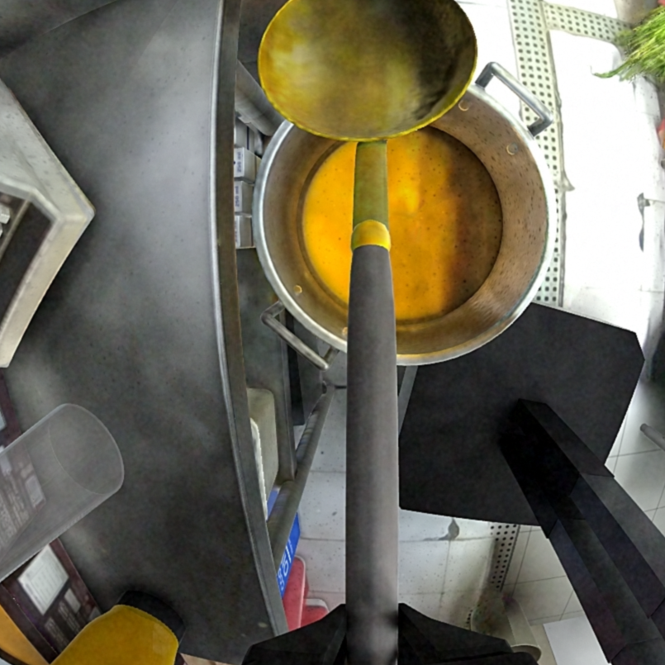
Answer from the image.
If I'm looking through this camera, how far away is the clear plastic cup seen at (x=46, y=491)?
Answer:
21.0cm.
How far into the scene is the point at (x=425, y=570), counting from the camera?
Answer:
130.7cm.
Distance from camera: which is greater, the long ladle seen at (x=330, y=78) or the point at (x=565, y=585)?
Answer:
The point at (x=565, y=585).
If I'm looking through this camera, how far away is the point at (x=76, y=578)?
Answer:
33.7cm.
Does the point at (x=290, y=334) fall at a range of less than 20cm from the camera? Return a boolean.
Answer:
False
how far away is the point at (x=629, y=82) from the camera in this shot
Answer:
82.0cm.
What's the camera's distance to the point at (x=189, y=341)?
Answer:
26.0cm.
What's the depth of the point at (x=236, y=526) in this frame?
Answer:
29.0cm.
